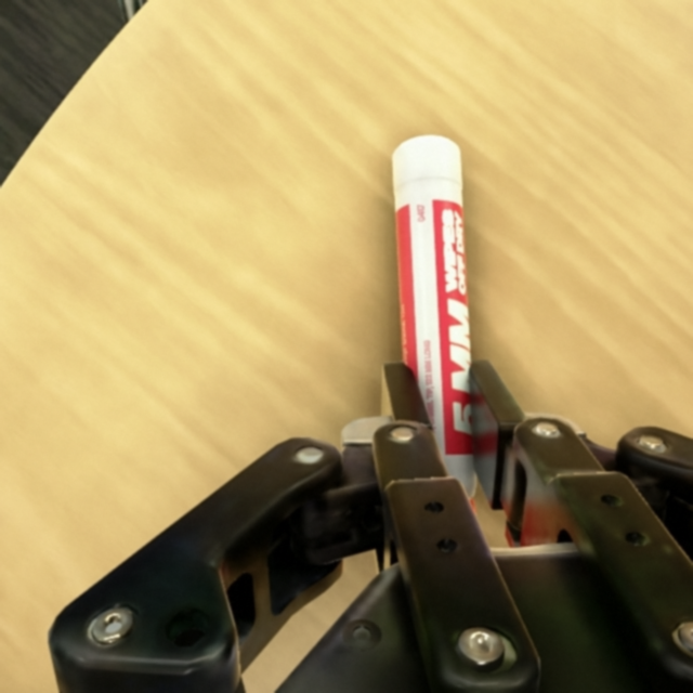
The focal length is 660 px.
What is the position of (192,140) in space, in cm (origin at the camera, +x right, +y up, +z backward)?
(-4.5, 6.0, -19.1)

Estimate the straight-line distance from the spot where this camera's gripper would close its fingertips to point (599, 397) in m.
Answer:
0.048

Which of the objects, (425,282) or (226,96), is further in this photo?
(226,96)

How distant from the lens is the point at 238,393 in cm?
18.0

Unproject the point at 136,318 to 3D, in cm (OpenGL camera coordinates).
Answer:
(-5.8, 0.8, -18.2)

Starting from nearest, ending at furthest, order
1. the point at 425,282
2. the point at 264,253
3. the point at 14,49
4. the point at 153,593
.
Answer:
the point at 153,593, the point at 425,282, the point at 264,253, the point at 14,49

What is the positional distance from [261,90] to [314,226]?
0.147 feet

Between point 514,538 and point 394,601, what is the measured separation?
0.052 meters

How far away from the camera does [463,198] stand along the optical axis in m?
0.191

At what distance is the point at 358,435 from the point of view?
138 mm

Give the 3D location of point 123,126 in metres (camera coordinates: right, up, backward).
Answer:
(-0.065, 0.064, -0.191)

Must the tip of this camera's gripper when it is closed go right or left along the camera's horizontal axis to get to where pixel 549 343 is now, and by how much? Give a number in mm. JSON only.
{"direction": "right", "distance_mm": 34}

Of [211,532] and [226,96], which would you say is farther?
[226,96]

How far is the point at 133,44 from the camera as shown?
0.195 m

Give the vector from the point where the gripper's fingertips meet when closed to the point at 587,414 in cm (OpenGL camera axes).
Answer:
(4.4, -0.6, -0.8)

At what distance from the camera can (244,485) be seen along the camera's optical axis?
112 mm

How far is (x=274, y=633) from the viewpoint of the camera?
0.114 m

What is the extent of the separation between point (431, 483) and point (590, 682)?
1.40 inches

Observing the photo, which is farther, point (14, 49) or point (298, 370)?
point (14, 49)

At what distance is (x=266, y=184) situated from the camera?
189 millimetres

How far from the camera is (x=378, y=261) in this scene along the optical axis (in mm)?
187

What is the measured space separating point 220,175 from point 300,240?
0.030 meters

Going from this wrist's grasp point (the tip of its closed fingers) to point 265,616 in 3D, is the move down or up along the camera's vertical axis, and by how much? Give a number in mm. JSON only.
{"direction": "down", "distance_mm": 33}

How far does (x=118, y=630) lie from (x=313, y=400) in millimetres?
103

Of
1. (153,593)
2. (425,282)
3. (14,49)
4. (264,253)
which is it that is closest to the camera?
(153,593)

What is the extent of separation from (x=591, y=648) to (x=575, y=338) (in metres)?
0.116

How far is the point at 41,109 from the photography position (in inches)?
38.46
